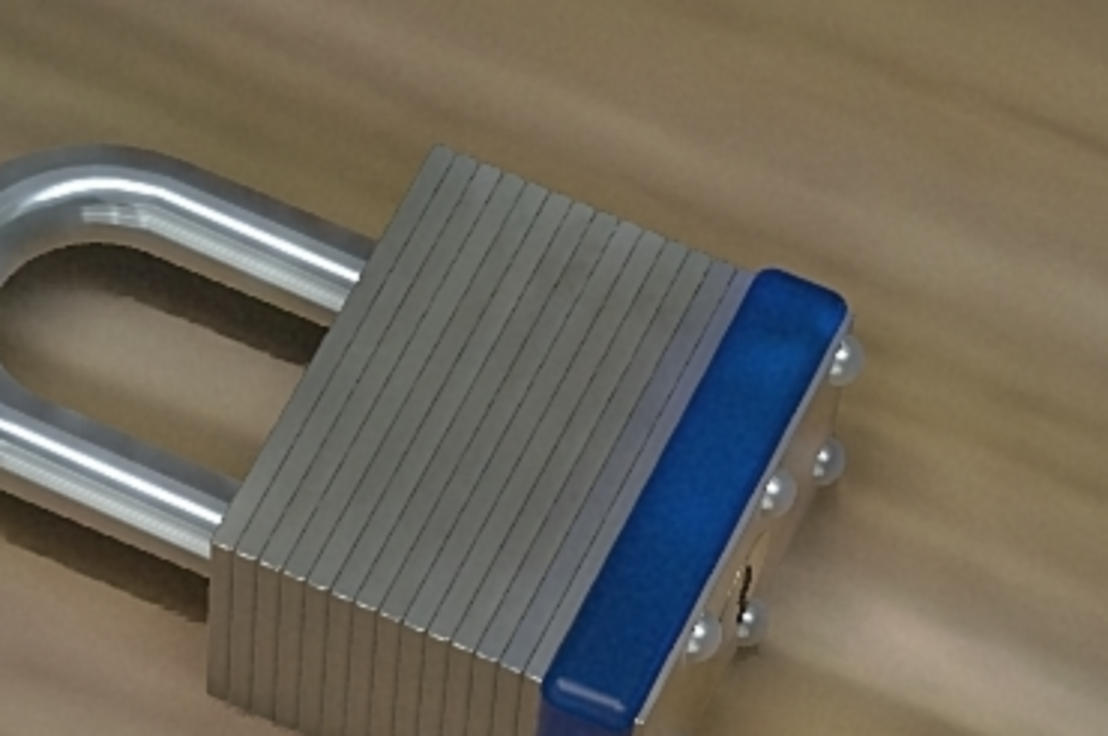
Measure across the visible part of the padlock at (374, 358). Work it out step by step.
True size ≈ 4.8 cm
Endpoints: (216, 700), (469, 155)
Size in the image = sqrt((469 - 216)^2 + (700 - 155)^2) = 601 px
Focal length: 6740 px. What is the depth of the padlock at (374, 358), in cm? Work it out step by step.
Depth = focal length * true size / size in the image = 6740 * 4.8 / 601 = 53.8 cm
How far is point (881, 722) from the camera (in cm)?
53.9
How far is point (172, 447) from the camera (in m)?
0.548
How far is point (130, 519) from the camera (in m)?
0.527
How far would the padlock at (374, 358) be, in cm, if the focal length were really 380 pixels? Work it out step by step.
Depth = focal length * true size / size in the image = 380 * 4.8 / 601 = 3.0 cm
